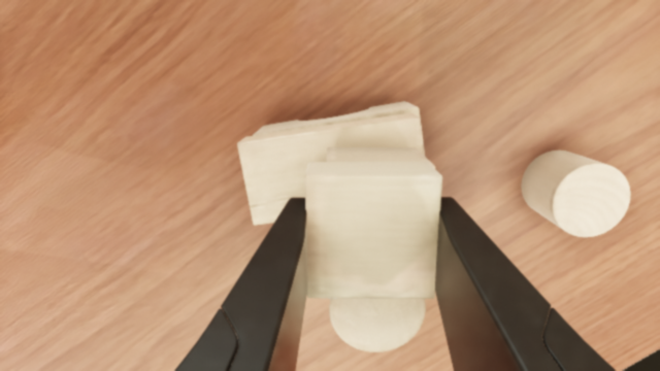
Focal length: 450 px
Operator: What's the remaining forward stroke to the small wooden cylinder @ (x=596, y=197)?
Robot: 4.4 centimetres
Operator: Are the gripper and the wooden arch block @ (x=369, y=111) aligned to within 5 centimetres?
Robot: Yep
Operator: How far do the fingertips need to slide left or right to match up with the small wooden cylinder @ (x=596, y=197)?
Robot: Right: 9.0 centimetres
